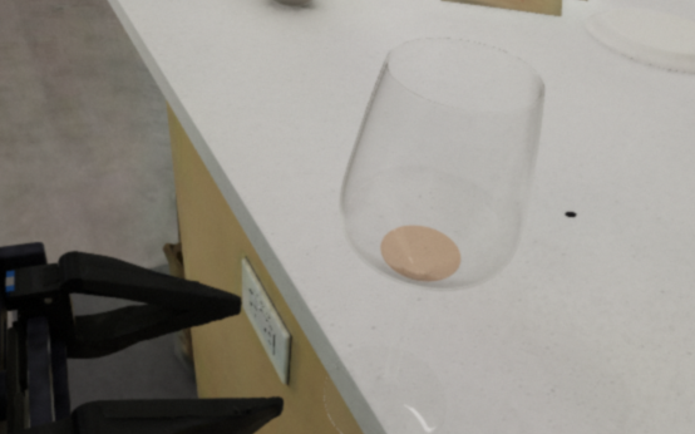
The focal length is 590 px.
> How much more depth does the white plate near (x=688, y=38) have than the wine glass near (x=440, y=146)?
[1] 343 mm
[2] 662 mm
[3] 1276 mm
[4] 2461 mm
[2]
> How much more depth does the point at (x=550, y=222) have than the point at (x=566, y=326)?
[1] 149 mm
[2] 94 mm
[2]
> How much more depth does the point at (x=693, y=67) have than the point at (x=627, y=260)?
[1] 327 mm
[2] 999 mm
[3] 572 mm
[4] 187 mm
[1]
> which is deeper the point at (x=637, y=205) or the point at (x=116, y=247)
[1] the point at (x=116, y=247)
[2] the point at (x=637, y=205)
[1]
